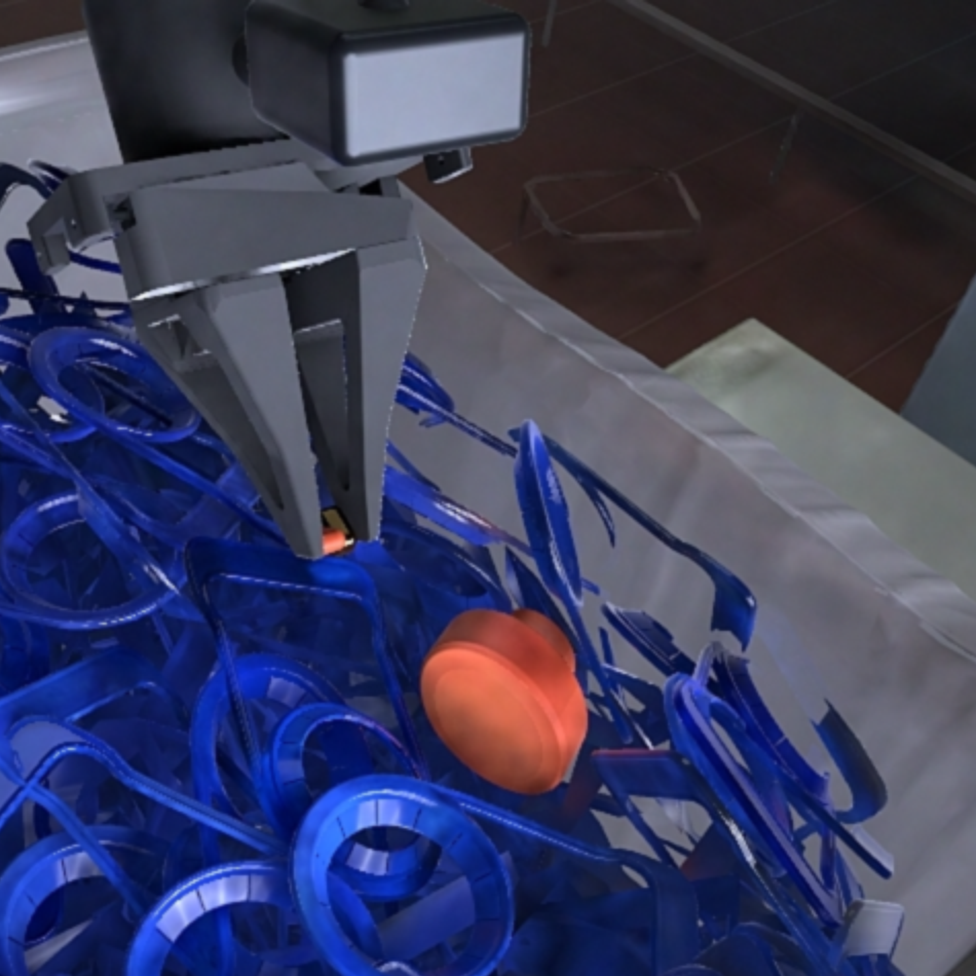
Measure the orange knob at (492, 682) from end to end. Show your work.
True span ≈ 5.4 cm
Edges: (433, 643), (581, 741)
Span in pixels = sqrt((581 - 433)^2 + (741 - 643)^2) = 178 px
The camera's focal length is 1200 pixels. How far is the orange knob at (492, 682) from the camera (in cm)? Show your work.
Depth = focal length * true span / span in pixels = 1200 * 5.4 / 178 = 36.4 cm
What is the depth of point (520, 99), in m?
0.227
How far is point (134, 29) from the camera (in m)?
0.278
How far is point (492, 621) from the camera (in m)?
0.367
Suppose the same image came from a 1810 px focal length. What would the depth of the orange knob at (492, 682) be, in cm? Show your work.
Depth = focal length * true span / span in pixels = 1810 * 5.4 / 178 = 54.9 cm
